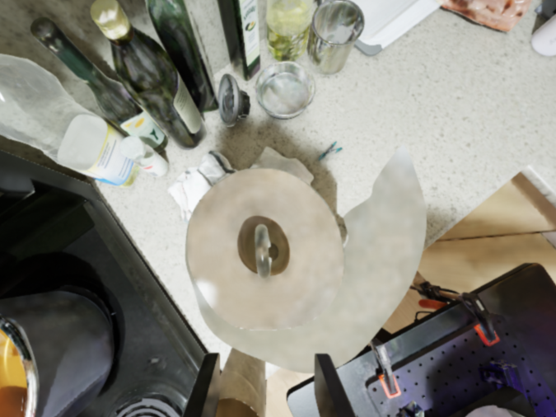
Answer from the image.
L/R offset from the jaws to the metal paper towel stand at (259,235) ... 0.004 m left
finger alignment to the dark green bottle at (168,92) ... 0.148 m left and 0.243 m up
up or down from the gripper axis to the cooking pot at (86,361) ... down
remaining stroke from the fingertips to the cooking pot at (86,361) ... 0.199 m
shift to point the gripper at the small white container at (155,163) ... 0.218 m left and 0.152 m up
